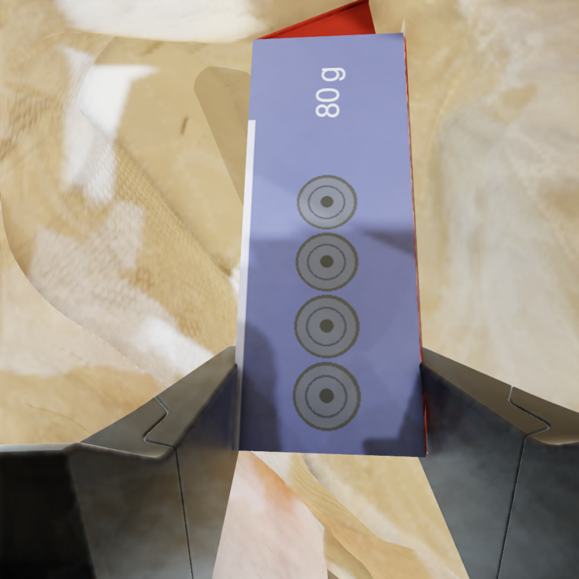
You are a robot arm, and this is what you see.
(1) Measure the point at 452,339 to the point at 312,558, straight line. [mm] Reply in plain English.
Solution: I'd say 114 mm.
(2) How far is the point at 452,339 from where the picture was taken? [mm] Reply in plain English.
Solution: I'd estimate 199 mm.
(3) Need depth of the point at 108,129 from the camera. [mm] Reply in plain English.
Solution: Estimated at 221 mm.
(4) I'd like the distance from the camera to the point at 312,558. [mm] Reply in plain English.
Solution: Maybe 134 mm.
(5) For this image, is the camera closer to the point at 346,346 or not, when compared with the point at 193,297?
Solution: yes
